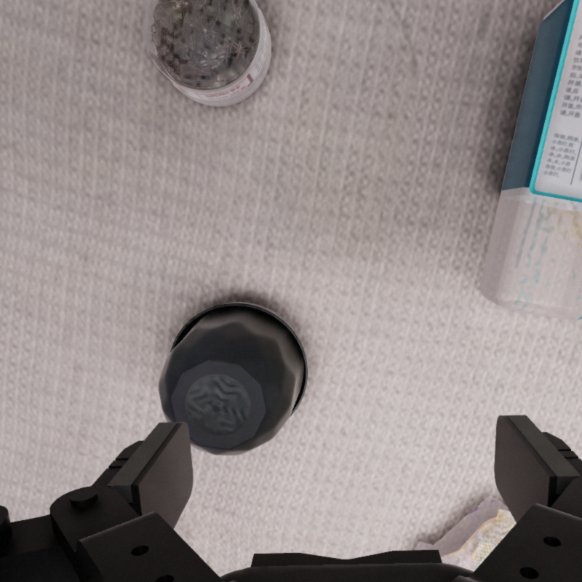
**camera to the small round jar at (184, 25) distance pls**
roughly 0.275 metres

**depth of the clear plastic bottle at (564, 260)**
roughly 0.257 metres

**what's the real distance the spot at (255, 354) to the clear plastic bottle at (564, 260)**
roughly 0.161 metres

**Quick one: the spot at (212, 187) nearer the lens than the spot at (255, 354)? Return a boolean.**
false

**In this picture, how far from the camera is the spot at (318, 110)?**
roughly 0.309 metres

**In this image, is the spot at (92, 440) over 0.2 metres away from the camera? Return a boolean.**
true

